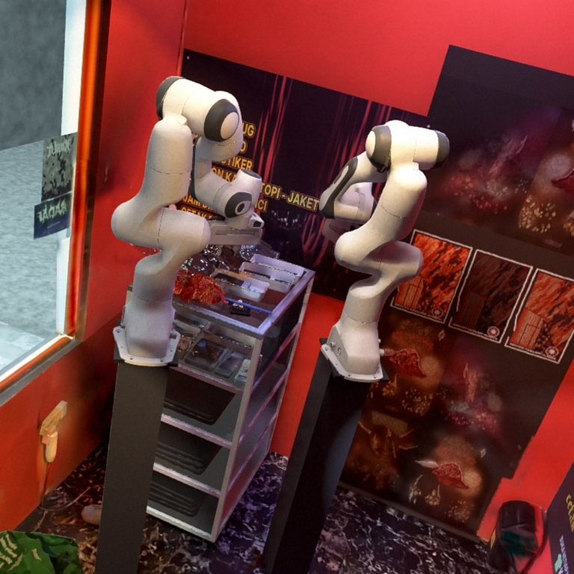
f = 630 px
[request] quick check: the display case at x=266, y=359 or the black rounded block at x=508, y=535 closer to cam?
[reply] the display case
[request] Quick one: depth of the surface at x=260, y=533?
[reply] 253 centimetres
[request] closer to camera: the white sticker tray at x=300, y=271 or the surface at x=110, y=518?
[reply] the surface at x=110, y=518
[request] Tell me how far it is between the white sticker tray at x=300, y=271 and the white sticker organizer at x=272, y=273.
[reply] 13 centimetres
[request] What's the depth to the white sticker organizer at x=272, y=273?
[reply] 229 centimetres
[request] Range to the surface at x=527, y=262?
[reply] 225 centimetres
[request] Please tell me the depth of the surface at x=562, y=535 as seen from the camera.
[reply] 234 centimetres
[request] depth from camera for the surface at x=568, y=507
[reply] 237 centimetres
